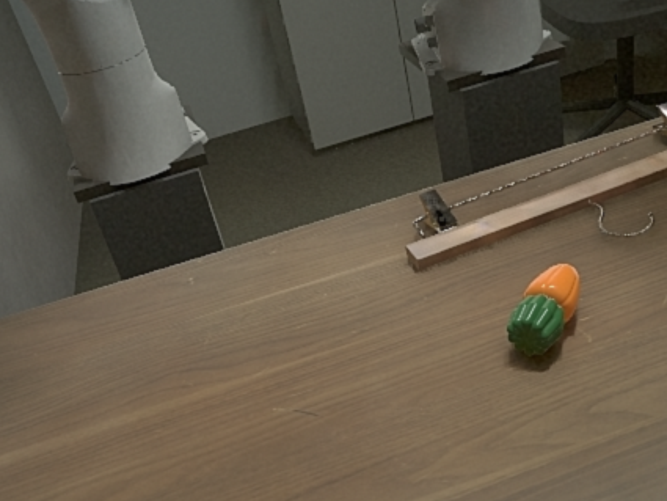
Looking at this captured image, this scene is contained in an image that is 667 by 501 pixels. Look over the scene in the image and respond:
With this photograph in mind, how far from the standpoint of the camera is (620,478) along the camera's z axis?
0.490 m

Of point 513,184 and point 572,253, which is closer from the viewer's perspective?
point 572,253

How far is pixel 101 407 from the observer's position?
0.653m

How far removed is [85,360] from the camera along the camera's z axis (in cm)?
71.5

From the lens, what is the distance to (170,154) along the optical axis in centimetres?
102.3

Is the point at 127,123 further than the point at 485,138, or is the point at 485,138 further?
the point at 485,138

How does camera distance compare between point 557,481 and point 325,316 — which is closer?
point 557,481

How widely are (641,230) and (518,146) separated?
43.7 cm

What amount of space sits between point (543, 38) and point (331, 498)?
2.624 ft

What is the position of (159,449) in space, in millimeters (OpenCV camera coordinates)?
(-129, 148, 596)

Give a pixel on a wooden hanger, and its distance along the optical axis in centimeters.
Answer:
(645, 173), 76.3 centimeters

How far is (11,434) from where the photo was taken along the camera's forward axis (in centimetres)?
64.8

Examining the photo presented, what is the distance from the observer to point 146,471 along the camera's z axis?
1.901 ft

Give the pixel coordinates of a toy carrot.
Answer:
(542,332)

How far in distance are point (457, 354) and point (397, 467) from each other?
0.388 feet

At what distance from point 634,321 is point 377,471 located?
23.2 cm

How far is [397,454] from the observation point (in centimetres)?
54.4

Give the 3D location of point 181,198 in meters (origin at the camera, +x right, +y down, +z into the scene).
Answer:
(-0.195, -0.066, 1.036)

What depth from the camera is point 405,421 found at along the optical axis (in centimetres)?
56.9
